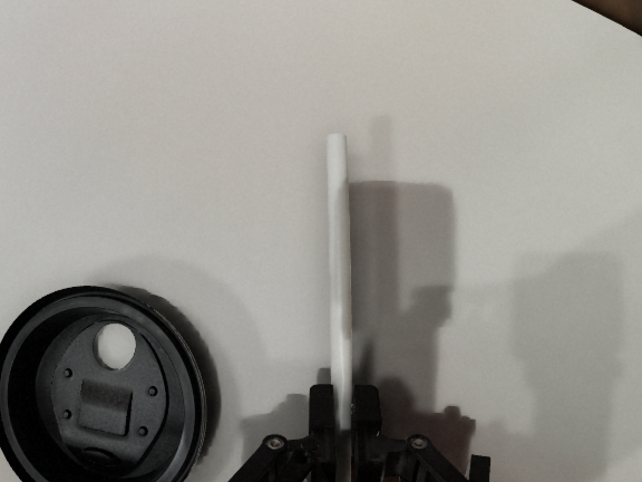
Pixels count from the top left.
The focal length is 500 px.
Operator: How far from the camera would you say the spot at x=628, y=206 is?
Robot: 20.3 cm
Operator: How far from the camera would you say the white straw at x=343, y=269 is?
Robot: 17.1 cm
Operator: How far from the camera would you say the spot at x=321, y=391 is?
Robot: 16.0 cm
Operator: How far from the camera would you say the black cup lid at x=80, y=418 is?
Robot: 17.6 cm
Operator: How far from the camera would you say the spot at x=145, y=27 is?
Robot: 21.1 cm
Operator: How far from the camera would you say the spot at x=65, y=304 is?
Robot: 17.3 cm
